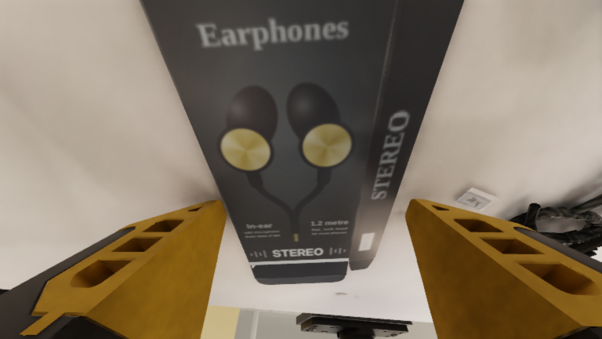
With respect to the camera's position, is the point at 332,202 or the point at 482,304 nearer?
the point at 482,304

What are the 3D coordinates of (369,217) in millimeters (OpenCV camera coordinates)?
(39, 27, 107)

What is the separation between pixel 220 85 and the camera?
0.06 meters

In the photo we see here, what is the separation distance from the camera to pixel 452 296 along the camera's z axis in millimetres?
65

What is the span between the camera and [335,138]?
7.6 cm

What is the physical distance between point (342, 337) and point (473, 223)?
388 mm

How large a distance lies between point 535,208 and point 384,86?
0.11 meters

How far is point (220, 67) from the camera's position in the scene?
2.38 inches

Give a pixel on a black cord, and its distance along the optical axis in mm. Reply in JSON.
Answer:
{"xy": [585, 216], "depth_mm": 103}

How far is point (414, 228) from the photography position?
9.1 centimetres

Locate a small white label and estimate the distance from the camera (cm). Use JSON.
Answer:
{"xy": [474, 195], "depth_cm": 10.0}

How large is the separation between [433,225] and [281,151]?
6.9 centimetres

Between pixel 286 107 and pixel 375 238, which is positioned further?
pixel 375 238

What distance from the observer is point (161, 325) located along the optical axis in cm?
5.8

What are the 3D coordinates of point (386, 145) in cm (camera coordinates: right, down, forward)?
(3.6, -1.0, 7.9)

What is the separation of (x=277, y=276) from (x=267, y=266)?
0.050ft

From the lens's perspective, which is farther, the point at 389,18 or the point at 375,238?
the point at 375,238

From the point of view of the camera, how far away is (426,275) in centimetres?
8.1

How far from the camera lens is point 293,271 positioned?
14.0 centimetres
